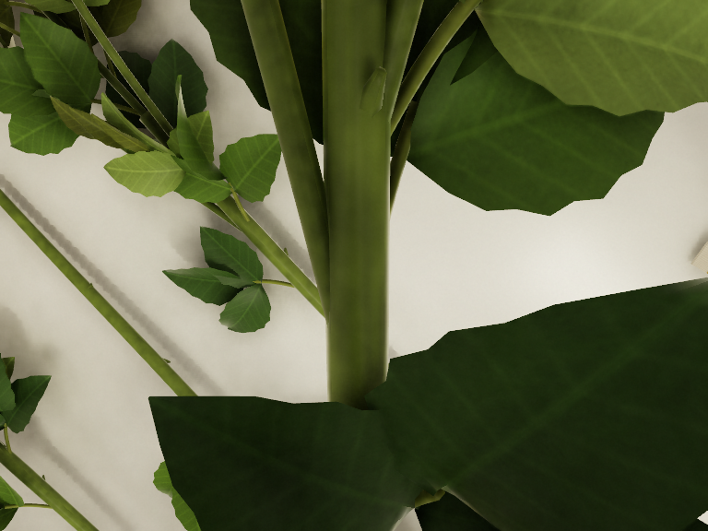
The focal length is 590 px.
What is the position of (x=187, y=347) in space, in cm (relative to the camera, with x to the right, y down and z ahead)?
(-8.0, 3.9, 28.5)

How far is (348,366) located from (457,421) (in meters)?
0.019

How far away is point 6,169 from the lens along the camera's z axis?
281 mm

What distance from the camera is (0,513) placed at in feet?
0.937

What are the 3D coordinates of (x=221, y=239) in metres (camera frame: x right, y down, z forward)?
(-0.053, -0.011, 0.239)

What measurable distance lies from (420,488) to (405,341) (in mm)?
204

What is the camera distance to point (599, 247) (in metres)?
0.238

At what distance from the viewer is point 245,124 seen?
0.835ft

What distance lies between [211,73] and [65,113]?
0.210 feet

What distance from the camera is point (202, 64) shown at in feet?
0.828

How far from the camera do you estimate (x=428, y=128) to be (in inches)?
2.56

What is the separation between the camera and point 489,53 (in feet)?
0.198

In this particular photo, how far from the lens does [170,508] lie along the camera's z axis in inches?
12.15

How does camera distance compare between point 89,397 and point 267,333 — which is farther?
point 89,397

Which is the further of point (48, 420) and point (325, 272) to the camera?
point (48, 420)

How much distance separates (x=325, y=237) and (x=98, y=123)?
172mm

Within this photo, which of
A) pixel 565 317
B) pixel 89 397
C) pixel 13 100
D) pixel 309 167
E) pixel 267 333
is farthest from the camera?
pixel 89 397
